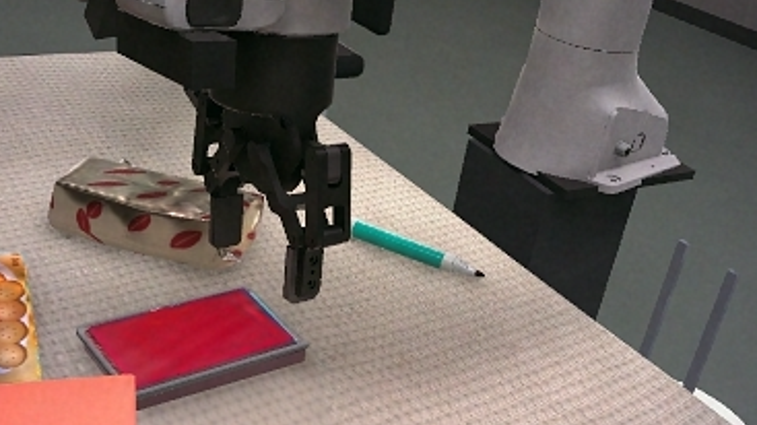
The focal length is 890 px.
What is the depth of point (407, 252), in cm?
74.6
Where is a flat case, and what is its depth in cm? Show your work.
Pixel: (246, 327)
Endpoints: (101, 369), (283, 317)
Apparent size = √((283 − 101)² + (369 − 317)²) = 189 px
Actual size ≈ 12.8 cm
Distance = focal length × actual size / apparent size = 890 × 12.8 / 189 = 60.3 cm
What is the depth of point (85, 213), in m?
0.681
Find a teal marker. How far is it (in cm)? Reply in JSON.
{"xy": [430, 258], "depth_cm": 73.9}
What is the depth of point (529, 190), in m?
0.945
